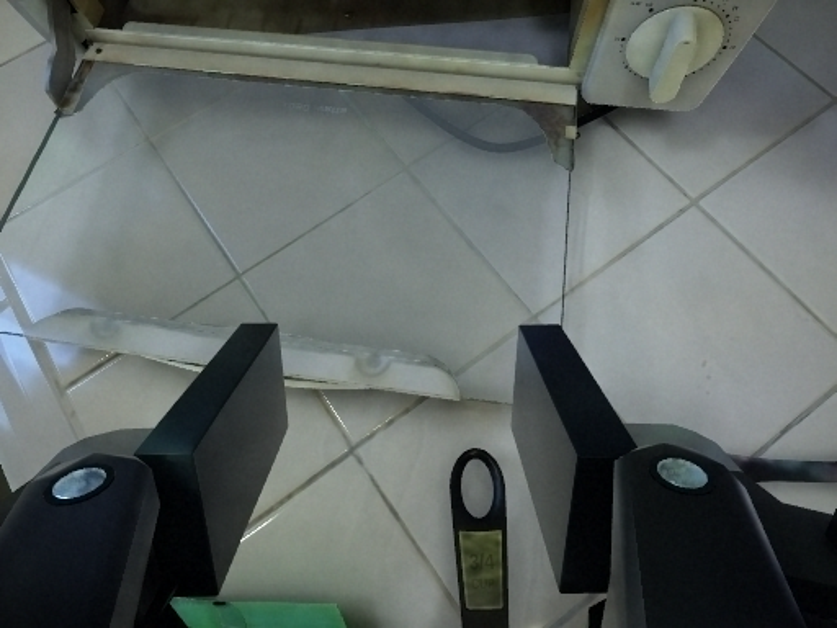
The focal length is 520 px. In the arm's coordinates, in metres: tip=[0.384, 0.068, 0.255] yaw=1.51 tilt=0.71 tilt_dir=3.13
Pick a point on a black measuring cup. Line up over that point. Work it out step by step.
Black measuring cup: at (479, 607)
Going straight down, the gripper lands at: (424, 447)
Gap right in the image ≈ 0.021 m
Gap up in the image ≈ -0.060 m
Image right, in the arm's axes = (cos(yaw), sin(yaw)) = (cos(1.51), sin(1.51)) = (0.061, 0.998)
Image up, in the arm's axes = (-sin(yaw), cos(yaw)) = (-0.998, 0.061)
Move = gap right · image right + gap up · image up = 0.021 · (0.061, 0.998) + (-0.060) · (-0.998, 0.061) = (0.061, 0.017) m
Target = tip + move = (0.384, 0.068) + (0.061, 0.017) = (0.445, 0.085) m
Distance to move = √(0.061² + 0.017²) = 0.063 m
Lined up before moving (within 0.02 m)? 0.063 ≥ 0.02, so no
